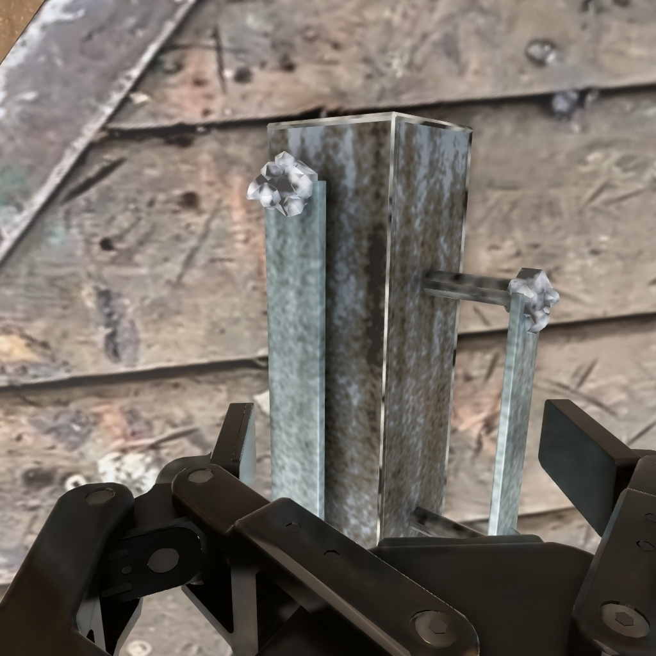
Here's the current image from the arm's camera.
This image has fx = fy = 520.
hey which is further back, the surface at (582, 619) or the surface at (589, 424)
The surface at (589, 424) is further away.
whats closer to the camera the surface at (360, 539) or the surface at (455, 626)
The surface at (455, 626) is closer.
Identify whichever of the surface at (523, 299) and the surface at (519, 596) lies farther from the camera.
Probably the surface at (523, 299).
The surface at (523, 299) from the surface at (582, 619), distance (cm)?
~8.5 centimetres
Estimate the camera's range to the surface at (426, 166). Measure in cm.
The surface at (426, 166) sits about 15.0 centimetres away.
